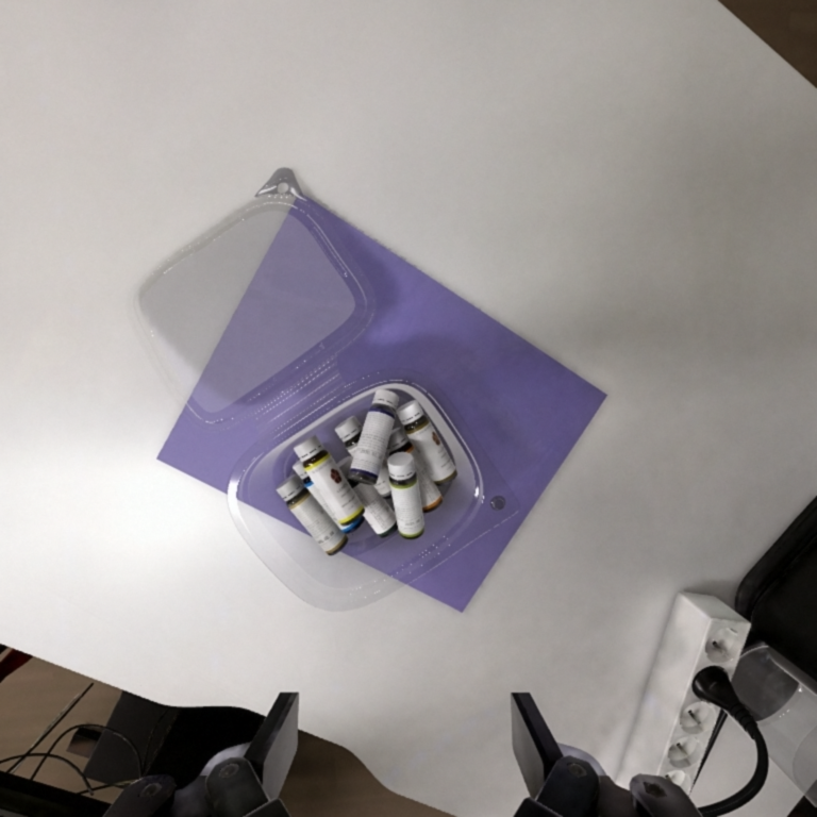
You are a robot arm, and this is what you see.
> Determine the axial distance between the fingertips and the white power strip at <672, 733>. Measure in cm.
24.7cm.
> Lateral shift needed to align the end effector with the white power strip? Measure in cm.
27.0cm right.
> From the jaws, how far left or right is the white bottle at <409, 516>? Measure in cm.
0.2cm right.
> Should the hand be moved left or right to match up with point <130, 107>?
Left.
